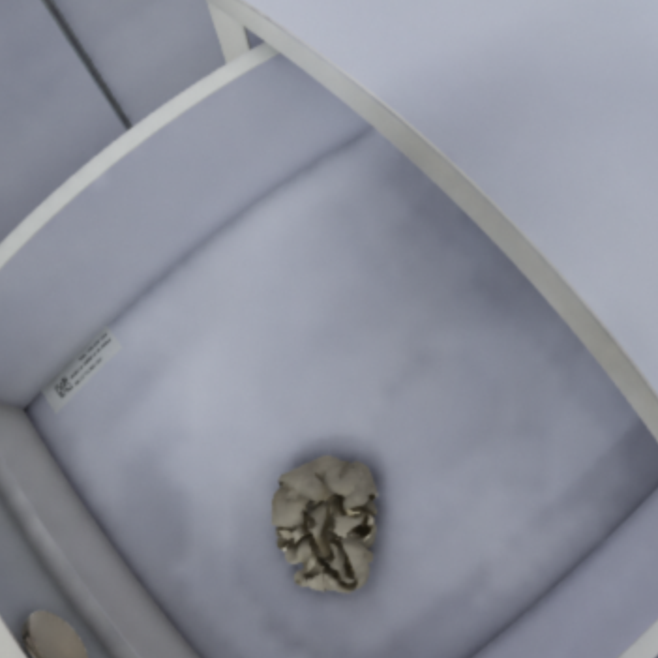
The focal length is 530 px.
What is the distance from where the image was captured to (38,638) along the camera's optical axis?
20.9 centimetres

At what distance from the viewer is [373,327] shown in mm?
377

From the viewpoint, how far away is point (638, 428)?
34.4 cm

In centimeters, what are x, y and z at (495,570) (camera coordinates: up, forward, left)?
(-16.0, 32.0, -11.4)

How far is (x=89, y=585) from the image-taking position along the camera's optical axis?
27.5 cm

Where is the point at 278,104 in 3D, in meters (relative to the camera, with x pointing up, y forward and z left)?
(0.152, 0.337, 0.034)

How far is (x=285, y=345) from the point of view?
0.378 m

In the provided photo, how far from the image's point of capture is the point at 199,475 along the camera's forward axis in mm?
354

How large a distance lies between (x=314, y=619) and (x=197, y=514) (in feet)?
0.357

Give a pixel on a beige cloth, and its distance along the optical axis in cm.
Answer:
(321, 522), 30.7 cm

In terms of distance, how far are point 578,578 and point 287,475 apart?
20.7 cm

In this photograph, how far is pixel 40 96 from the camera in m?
0.273

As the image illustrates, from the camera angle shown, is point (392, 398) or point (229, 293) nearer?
point (392, 398)

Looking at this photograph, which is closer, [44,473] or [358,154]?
[44,473]

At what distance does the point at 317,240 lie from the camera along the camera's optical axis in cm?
40.1

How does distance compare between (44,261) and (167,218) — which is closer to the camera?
(44,261)

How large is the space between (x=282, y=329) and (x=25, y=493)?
0.682 ft

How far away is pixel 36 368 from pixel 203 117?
214 mm
